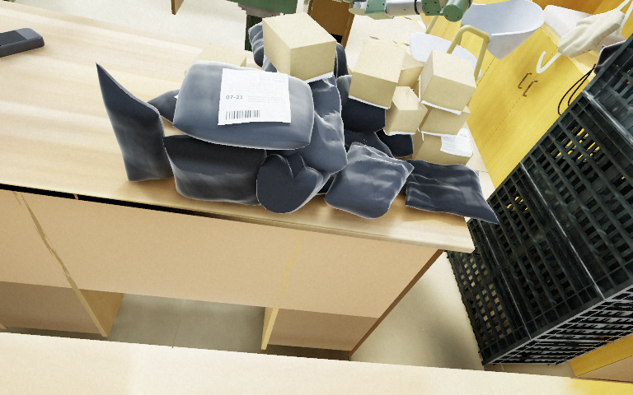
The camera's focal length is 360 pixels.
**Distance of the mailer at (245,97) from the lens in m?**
0.529

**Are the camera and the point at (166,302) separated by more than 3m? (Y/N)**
N

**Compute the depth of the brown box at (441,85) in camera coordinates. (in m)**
0.727

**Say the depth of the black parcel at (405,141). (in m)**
0.811

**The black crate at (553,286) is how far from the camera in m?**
1.071

